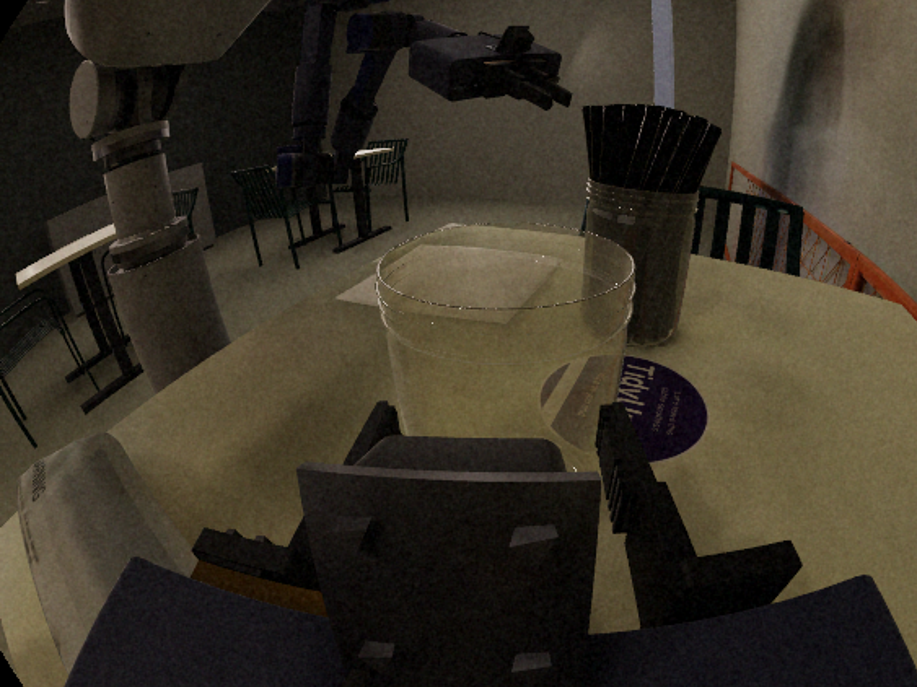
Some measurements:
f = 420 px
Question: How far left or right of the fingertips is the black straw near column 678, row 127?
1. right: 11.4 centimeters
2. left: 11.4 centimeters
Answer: 1. right: 11.4 centimeters

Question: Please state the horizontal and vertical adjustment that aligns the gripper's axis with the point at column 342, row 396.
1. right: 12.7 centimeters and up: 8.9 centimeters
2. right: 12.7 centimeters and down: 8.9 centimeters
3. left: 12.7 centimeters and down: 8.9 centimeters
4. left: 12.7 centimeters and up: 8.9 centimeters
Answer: 3. left: 12.7 centimeters and down: 8.9 centimeters

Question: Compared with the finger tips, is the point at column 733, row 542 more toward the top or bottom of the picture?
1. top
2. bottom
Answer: 2. bottom

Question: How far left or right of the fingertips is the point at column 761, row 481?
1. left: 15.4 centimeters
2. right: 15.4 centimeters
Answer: 2. right: 15.4 centimeters

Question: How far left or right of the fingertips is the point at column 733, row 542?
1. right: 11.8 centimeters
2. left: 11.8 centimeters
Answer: 1. right: 11.8 centimeters

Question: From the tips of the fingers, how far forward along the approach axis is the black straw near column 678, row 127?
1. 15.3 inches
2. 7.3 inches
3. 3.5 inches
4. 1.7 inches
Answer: 2. 7.3 inches

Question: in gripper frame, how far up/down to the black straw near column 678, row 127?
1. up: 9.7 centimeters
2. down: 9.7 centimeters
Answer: 1. up: 9.7 centimeters

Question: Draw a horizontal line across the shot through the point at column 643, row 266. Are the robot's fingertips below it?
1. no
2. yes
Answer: 2. yes

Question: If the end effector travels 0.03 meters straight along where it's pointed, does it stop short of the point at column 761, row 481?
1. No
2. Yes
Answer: 2. Yes

